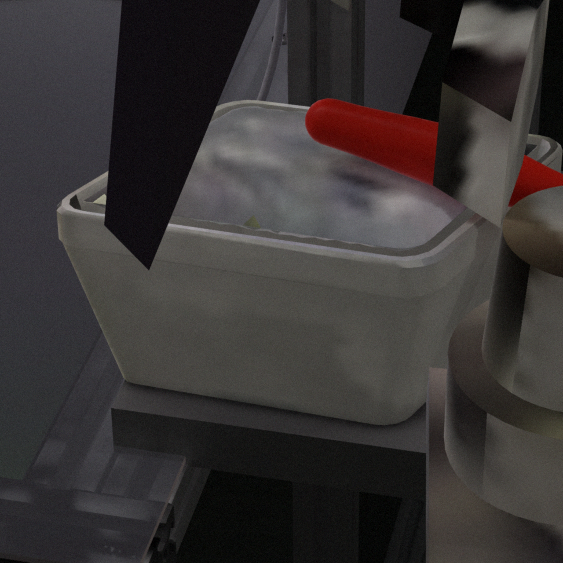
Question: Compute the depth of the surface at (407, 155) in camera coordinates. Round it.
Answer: About 77 centimeters.

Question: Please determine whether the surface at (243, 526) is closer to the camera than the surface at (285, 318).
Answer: No.

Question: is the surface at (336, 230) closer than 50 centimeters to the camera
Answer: No.

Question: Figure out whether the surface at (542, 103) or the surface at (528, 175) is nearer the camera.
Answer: The surface at (528, 175).

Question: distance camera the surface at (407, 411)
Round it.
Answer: About 81 centimeters.

